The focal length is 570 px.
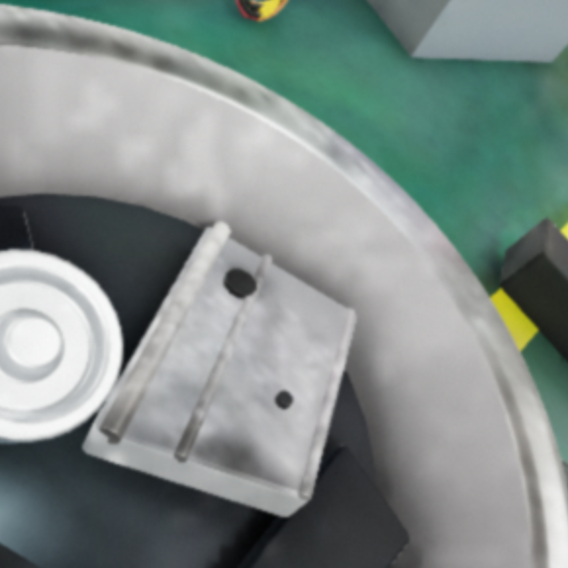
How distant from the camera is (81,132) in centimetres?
12.3

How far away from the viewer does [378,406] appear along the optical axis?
5.07 inches

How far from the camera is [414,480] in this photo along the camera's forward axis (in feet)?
0.383

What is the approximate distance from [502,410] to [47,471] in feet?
0.277

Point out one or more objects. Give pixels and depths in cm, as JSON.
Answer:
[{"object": "rectangular plate", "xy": [190, 380], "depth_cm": 9.4}, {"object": "round cap", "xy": [2, 382], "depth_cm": 7.9}]

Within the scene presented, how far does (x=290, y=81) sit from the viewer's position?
9.35 inches

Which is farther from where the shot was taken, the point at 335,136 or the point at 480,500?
the point at 335,136

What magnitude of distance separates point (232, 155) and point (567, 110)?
29.2cm

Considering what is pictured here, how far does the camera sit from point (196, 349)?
100 millimetres

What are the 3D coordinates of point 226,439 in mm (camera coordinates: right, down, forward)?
(-9, 25, 90)

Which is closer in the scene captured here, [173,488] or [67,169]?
[173,488]

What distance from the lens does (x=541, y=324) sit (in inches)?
8.31

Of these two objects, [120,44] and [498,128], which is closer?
[120,44]

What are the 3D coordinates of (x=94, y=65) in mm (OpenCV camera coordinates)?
(-38, -44, 117)

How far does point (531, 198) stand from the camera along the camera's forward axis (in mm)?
271

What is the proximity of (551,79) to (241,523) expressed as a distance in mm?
362

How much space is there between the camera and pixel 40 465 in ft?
0.295
